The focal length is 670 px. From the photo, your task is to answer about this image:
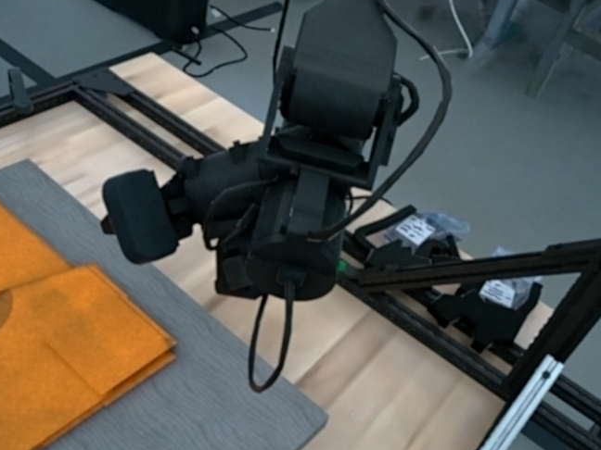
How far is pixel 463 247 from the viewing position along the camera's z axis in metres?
2.235

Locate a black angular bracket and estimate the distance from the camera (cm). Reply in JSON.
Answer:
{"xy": [486, 326], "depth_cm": 78.4}

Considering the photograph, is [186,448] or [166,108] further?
[166,108]

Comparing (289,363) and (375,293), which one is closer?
(289,363)

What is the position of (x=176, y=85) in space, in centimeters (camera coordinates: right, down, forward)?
(-19.1, -21.6, 108.1)

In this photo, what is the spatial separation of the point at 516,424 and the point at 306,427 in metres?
0.222

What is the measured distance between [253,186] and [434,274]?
355 millimetres

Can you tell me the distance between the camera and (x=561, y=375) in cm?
77.2

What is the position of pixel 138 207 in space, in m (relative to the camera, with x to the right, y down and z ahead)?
(-0.105, -0.011, 0.449)

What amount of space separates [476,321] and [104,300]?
1.389 feet

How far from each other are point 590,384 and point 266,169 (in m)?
1.753

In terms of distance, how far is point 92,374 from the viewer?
0.575 meters

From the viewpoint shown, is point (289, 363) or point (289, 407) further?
point (289, 363)

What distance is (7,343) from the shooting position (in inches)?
23.05

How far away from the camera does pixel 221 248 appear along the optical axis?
0.472 metres

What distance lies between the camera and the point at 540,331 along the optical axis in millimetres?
677

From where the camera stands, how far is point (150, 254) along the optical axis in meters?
0.450

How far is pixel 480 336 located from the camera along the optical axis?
770 millimetres
